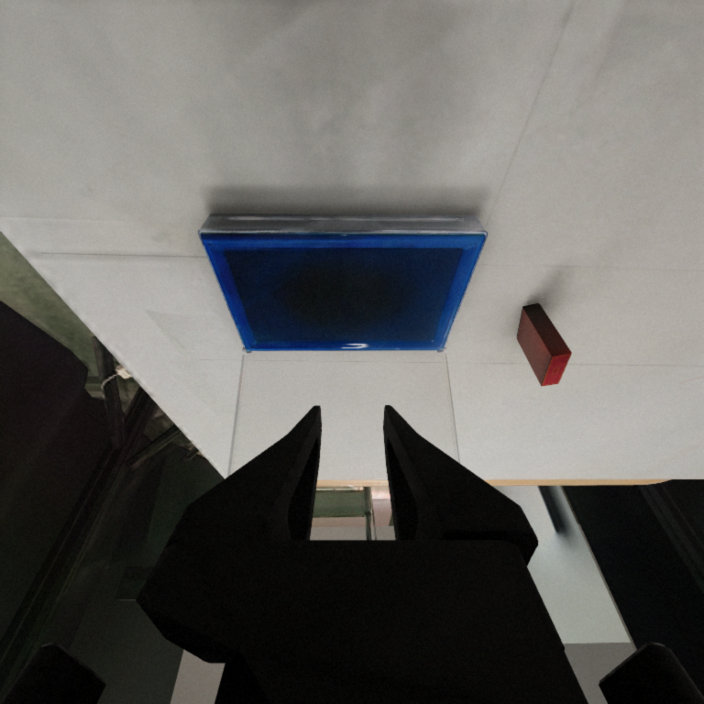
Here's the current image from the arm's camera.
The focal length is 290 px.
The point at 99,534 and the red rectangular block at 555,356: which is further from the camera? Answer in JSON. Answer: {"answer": "point at 99,534"}
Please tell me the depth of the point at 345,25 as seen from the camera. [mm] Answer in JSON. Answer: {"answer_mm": 98}
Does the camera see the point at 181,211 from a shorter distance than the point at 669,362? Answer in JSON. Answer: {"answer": true}
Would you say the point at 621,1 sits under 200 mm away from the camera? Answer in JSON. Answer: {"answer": true}
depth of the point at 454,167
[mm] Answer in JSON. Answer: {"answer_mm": 131}
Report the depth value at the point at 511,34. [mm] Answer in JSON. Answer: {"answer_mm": 100}
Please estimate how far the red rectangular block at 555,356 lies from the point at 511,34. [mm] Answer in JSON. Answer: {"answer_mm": 142}
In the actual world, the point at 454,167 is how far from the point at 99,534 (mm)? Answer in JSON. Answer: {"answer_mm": 1948}
